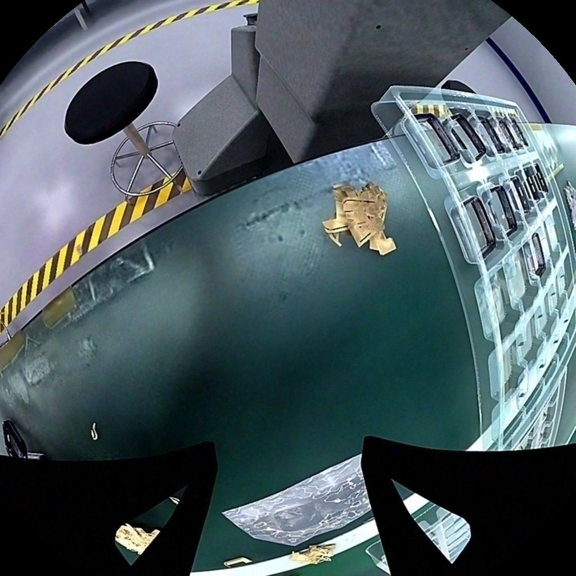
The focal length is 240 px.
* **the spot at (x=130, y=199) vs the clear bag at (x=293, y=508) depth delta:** 0.69 m
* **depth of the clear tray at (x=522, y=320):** 0.15 m
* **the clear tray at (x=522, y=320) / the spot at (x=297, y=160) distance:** 0.34 m
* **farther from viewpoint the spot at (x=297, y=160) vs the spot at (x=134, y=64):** the spot at (x=134, y=64)
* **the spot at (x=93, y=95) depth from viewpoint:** 0.36 m
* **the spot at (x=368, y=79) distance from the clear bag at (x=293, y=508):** 0.38 m
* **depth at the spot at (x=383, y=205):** 0.14 m
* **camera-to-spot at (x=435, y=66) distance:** 0.14 m
